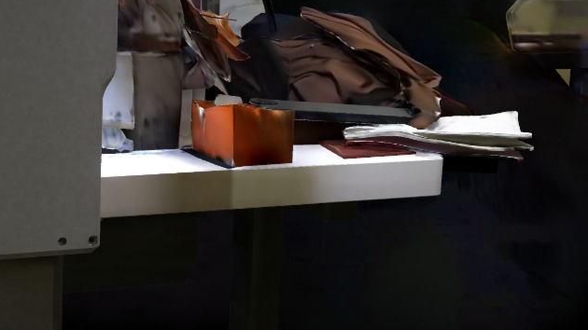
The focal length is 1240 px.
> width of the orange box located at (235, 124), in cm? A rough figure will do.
approx. 6 cm
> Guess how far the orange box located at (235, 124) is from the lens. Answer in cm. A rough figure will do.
approx. 115 cm
